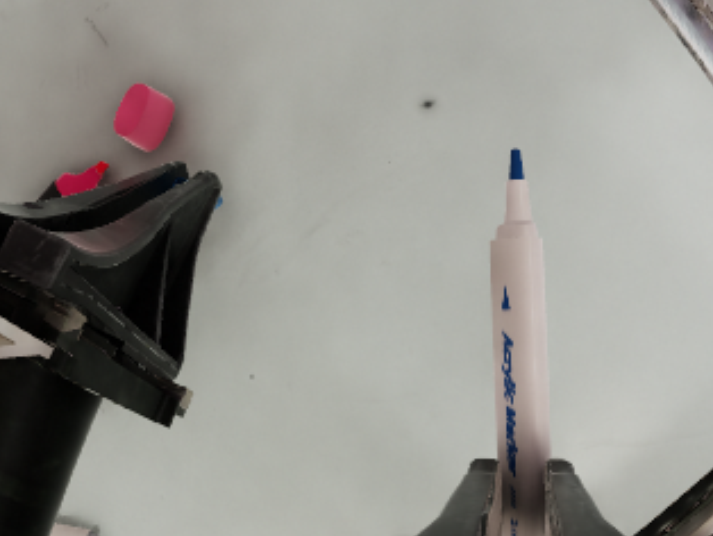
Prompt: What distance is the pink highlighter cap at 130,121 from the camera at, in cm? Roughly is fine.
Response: The camera is 29 cm from the pink highlighter cap at 130,121.

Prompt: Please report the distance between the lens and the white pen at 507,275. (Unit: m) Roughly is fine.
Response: I'd estimate 0.14 m.

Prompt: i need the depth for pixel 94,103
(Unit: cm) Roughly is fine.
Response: Pixel 94,103 sits about 32 cm away.

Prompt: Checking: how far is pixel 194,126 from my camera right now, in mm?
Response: About 316 mm from the camera.

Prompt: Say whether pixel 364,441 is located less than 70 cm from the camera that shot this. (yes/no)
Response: Yes

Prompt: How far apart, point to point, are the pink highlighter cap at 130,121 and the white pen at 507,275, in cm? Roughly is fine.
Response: Somewhere around 21 cm.

